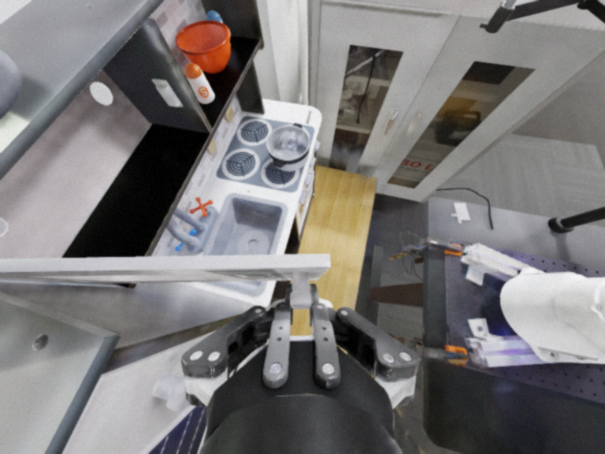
Find the gripper displacement, left-right and up-down in the camera view, that aligns it with the faucet at x=179, y=232. Use centimetres.
Answer:
22.6 cm left, then 3.1 cm up
How far left or right should I steer the arm to line up with the shaker at x=198, y=85? Use centimetres.
Answer:
19.2 cm left
Moving forward 7 cm along where it's aimed, does the hand stay short of the faucet at x=179, y=232? Write 1 for yes and 0 for no.
Answer:
1
From the fingertips, how far forward (along the gripper axis) is the shaker at x=198, y=85? Use centimetres.
Answer:
Approx. 20.7 cm
